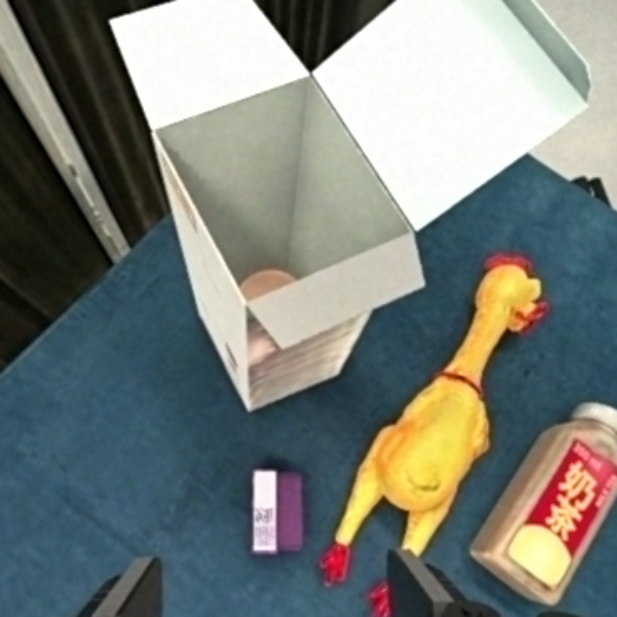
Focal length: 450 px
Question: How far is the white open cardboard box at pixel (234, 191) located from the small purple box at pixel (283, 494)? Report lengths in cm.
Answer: 21.3 cm

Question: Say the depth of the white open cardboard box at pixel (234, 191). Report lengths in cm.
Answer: 30.0 cm

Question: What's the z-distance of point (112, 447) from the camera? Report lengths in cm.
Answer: 35.1 cm

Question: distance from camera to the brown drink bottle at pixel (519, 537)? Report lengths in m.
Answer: 0.302 m

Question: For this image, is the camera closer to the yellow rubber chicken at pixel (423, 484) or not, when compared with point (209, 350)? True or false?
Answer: True

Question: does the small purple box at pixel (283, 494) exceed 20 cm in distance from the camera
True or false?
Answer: True

